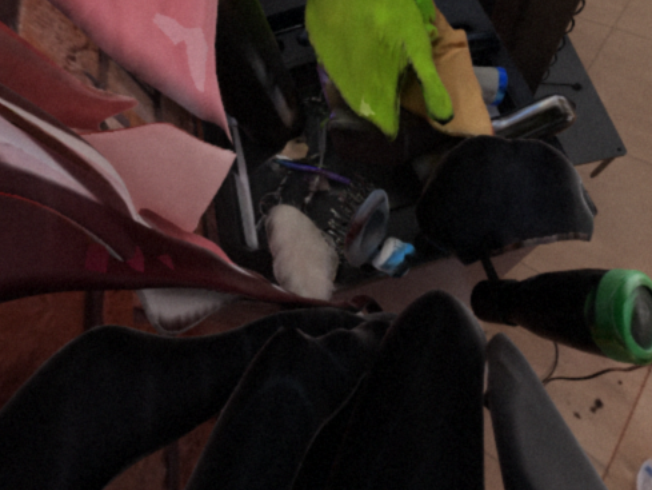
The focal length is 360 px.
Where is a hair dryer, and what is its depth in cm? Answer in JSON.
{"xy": [636, 307], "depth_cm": 28.4}
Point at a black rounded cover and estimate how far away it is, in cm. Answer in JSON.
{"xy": [460, 219], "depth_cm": 26.2}
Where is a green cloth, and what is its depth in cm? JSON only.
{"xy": [372, 14], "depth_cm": 31.0}
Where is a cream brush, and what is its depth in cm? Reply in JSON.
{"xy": [295, 234], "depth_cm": 27.8}
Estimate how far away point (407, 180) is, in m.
0.404
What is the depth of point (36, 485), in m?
0.064
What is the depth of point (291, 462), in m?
0.073
